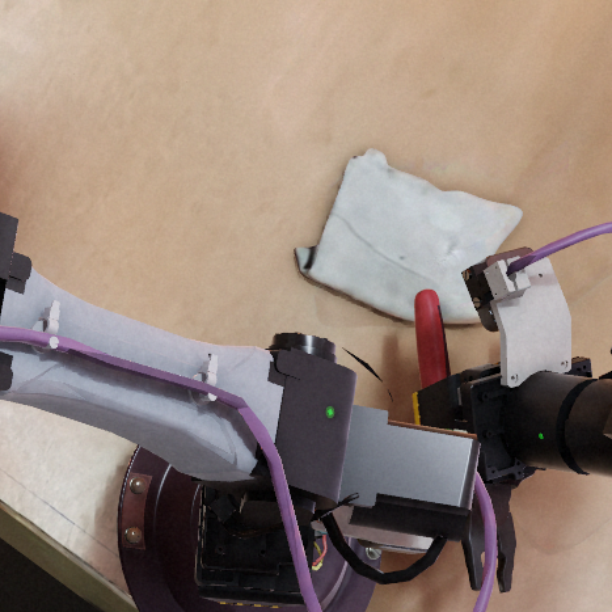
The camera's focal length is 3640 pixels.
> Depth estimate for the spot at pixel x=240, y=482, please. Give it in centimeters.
177 cm.
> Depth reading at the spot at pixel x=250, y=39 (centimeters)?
227 cm.
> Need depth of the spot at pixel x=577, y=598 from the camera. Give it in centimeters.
235 cm.
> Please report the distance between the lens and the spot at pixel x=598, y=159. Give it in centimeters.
240 cm.
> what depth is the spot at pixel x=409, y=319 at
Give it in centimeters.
230 cm.
